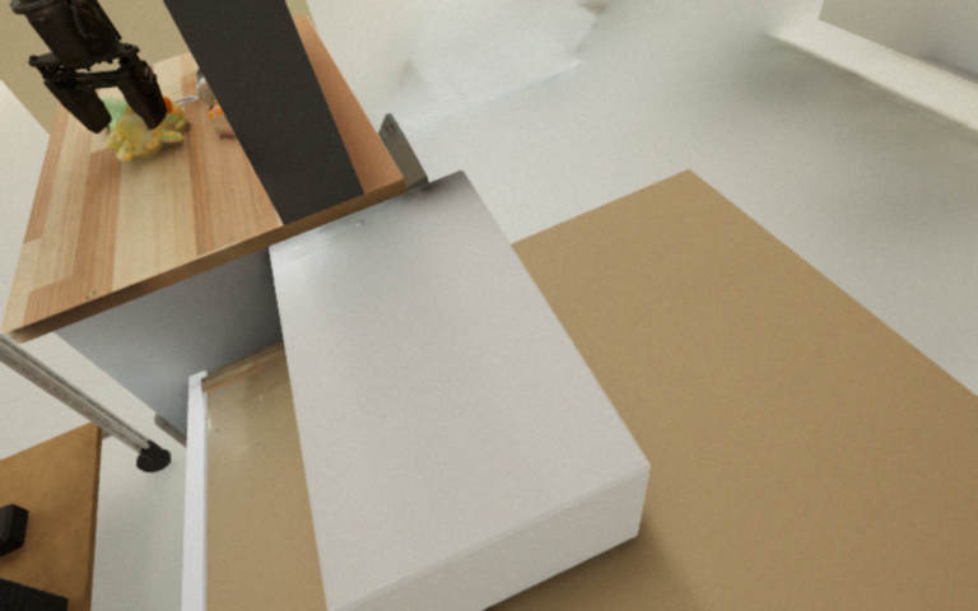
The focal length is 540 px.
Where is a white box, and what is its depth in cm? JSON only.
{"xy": [474, 435], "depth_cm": 28.0}
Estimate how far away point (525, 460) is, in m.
0.267
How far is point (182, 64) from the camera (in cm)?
61.3
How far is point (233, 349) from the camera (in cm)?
46.8
